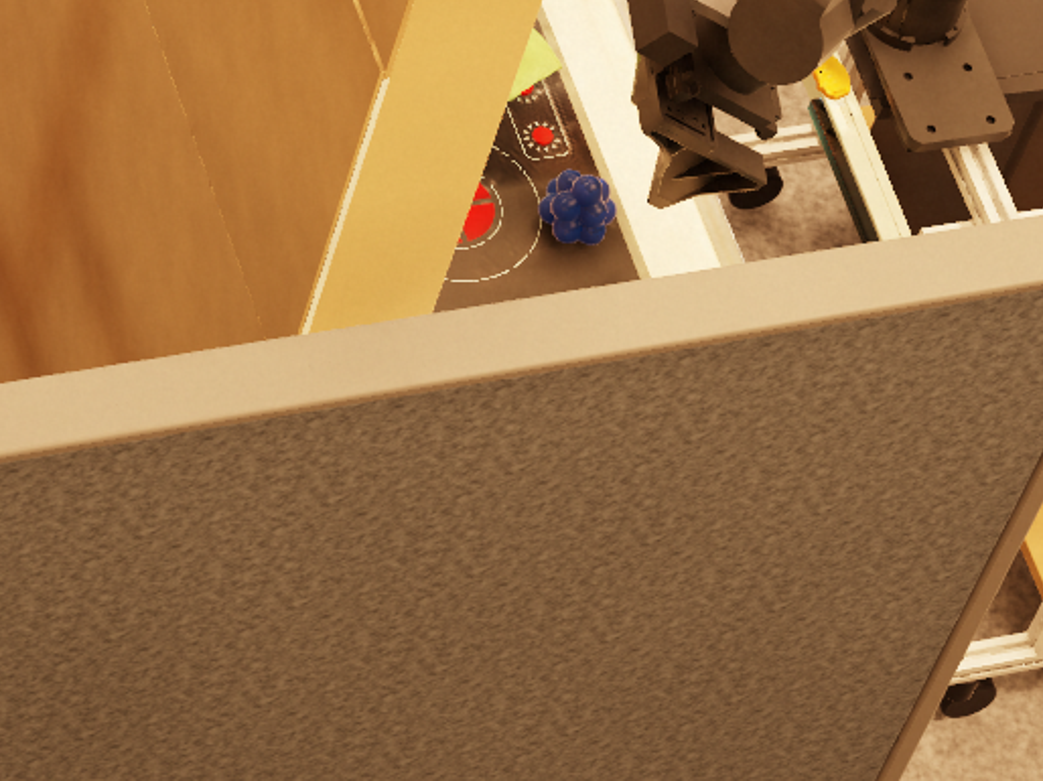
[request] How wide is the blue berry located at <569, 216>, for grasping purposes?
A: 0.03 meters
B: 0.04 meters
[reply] B
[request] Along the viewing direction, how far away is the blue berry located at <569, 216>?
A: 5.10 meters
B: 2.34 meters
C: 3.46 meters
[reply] C
